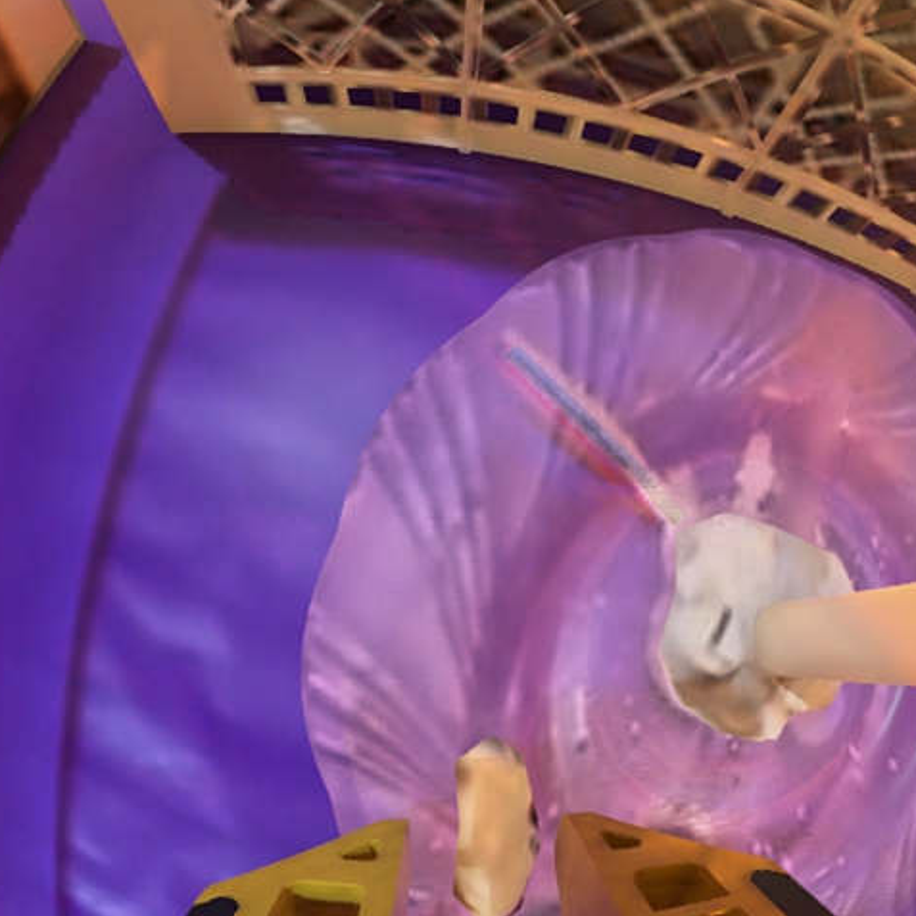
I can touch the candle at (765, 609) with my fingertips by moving 6 cm to the right, 3 cm up and 3 cm forward.
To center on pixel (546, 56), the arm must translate right.
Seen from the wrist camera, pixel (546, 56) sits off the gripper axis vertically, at 15 cm up.
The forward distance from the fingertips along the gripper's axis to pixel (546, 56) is 8 cm.
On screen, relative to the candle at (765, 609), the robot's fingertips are lower.
